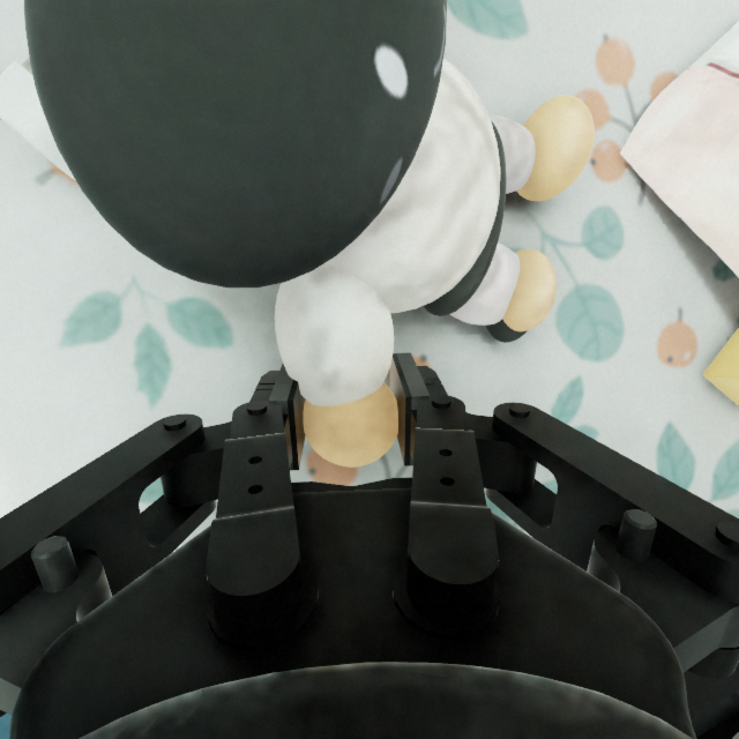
Operator: Report the depth value at the surface at (x=101, y=478).
A: 17 centimeters B: 9 centimeters
Robot: B: 9 centimeters
Operator: What's the depth to the surface at (x=300, y=90)?
A: 7 centimeters B: 4 centimeters
Robot: A: 7 centimeters
Operator: What distance separates the surface at (x=66, y=192) from the surface at (x=101, y=478)?
A: 6 centimeters B: 3 centimeters C: 13 centimeters D: 26 centimeters
Robot: C: 13 centimeters
Operator: How distant is the surface at (x=219, y=232) from the surface at (x=35, y=102)?
A: 10 centimeters B: 17 centimeters
Robot: A: 10 centimeters
Operator: Give me the range from the camera to the surface at (x=66, y=192).
A: 16 centimeters B: 26 centimeters
Robot: A: 16 centimeters
